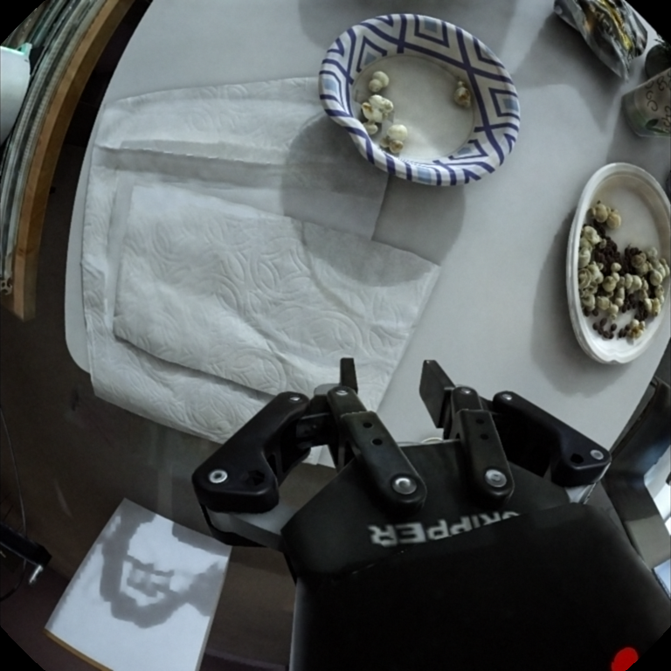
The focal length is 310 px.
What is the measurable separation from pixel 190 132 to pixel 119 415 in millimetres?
1502

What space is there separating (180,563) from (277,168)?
77.35 inches

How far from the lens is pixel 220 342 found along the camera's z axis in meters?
0.259

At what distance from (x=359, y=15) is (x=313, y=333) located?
296 millimetres

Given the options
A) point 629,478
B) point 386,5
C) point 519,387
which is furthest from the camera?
point 629,478

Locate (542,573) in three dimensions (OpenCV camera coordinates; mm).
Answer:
(26, 29, 23)

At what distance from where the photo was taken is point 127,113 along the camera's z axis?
0.188 m

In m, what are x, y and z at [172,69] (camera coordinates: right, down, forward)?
(-0.151, -0.246, 0.177)

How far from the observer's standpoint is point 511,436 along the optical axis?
0.391 ft

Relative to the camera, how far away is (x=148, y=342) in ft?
0.849

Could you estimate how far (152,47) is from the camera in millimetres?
165

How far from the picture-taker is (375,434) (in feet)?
0.281

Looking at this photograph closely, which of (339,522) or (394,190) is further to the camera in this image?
(394,190)

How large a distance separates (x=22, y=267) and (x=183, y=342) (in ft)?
1.025

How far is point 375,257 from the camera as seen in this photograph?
23.4 centimetres

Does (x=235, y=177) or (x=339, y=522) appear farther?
(x=235, y=177)

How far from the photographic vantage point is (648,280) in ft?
0.732
